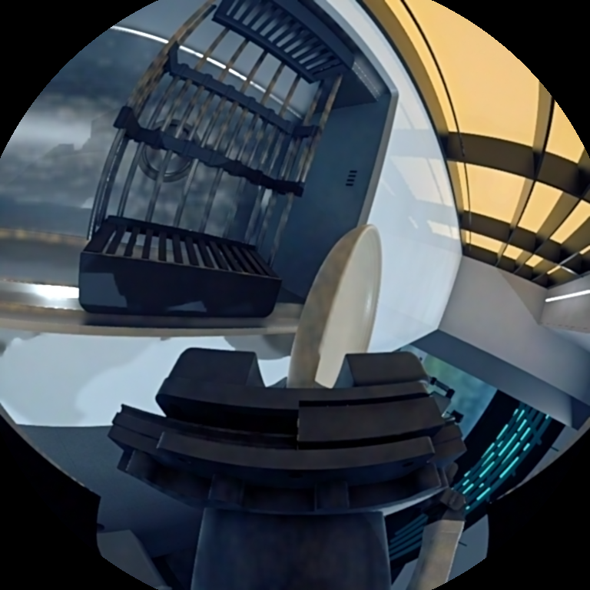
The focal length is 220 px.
I want the one farther from the camera, the point at x=165, y=336 or the black dish rack at x=250, y=297.
the black dish rack at x=250, y=297
For the point at x=516, y=322 and the point at x=311, y=94, which is farther from the camera?
the point at x=516, y=322
Is the point at x=58, y=331 or is the point at x=264, y=304 the farther one from the camera?
the point at x=264, y=304
Do you think the point at x=508, y=319 or the point at x=256, y=300 is closer to the camera?
the point at x=256, y=300
How much distance lies between the point at x=165, y=336 and the black dish rack at x=250, y=297, point to point in metres?
0.105 m
How far apart, point to point, are the point at x=508, y=319 and the point at x=256, y=300 in metres?
1.735 m
Checking: how far is the point at x=58, y=331 from the point at x=264, y=304 in metres?
0.211 m
